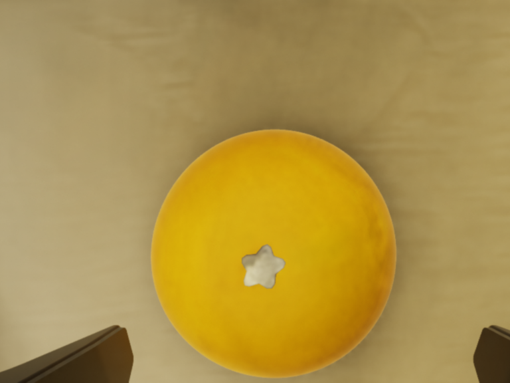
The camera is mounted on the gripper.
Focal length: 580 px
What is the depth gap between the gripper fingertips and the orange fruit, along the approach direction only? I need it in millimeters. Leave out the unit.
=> 35
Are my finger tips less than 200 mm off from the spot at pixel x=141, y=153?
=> Yep
